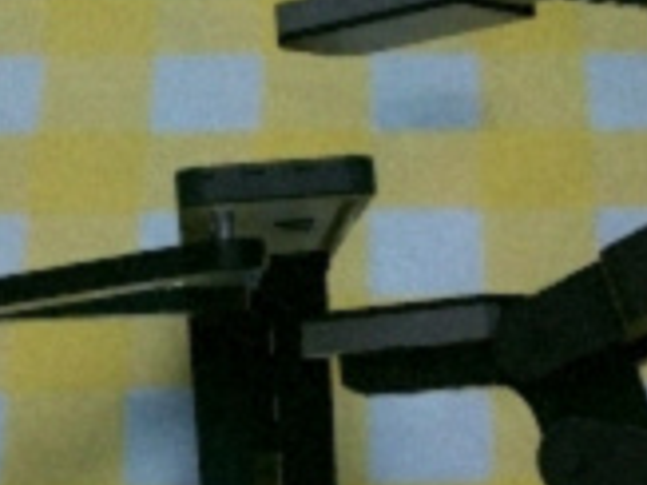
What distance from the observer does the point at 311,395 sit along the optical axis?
512 mm

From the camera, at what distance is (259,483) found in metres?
0.604

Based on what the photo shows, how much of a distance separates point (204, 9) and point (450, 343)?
298mm

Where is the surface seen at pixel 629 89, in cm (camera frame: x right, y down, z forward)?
(7.6, -3.8, 68.7)

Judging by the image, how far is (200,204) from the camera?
402 millimetres

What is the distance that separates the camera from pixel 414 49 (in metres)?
0.698

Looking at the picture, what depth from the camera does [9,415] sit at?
619mm

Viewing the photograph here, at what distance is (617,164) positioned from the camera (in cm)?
66.9

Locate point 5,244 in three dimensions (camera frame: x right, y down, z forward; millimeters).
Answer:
(-74, 0, 655)

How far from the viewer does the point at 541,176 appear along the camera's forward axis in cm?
66.6

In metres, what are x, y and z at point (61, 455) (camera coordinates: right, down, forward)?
(-0.057, 0.047, 0.611)

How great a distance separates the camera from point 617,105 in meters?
0.683

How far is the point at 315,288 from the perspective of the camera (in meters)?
0.499
